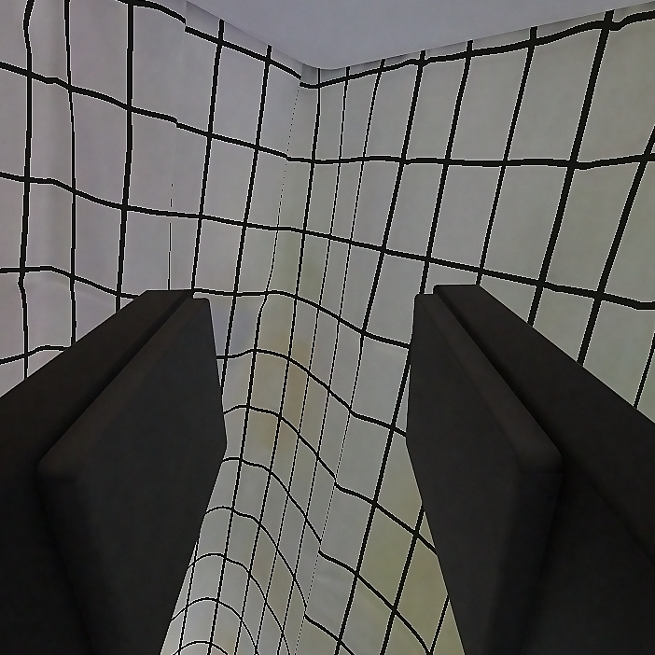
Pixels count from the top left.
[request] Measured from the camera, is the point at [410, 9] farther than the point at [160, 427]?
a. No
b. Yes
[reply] b.
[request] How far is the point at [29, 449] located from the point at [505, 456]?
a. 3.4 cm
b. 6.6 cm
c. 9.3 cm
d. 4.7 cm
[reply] a.
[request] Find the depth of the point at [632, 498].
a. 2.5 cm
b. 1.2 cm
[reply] a.
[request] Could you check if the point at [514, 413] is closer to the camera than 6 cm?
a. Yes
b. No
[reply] a.
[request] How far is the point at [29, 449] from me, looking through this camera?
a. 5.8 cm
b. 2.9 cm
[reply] b.
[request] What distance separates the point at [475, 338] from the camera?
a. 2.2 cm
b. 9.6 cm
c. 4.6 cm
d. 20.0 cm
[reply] c.
